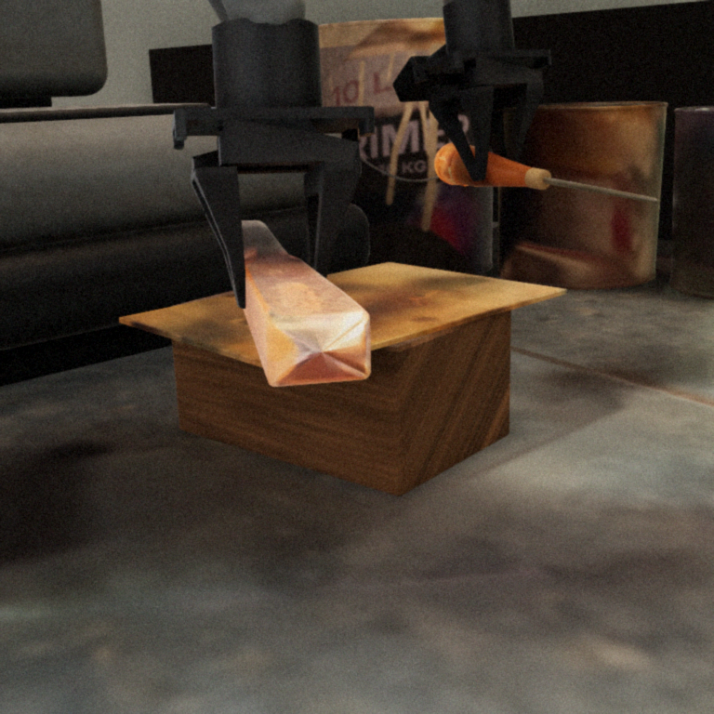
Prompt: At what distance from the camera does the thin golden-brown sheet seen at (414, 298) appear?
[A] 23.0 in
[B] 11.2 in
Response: A

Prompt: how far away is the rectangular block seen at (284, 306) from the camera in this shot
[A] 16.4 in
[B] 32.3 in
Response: A

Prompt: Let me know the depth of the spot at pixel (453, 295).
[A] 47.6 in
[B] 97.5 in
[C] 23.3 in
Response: C

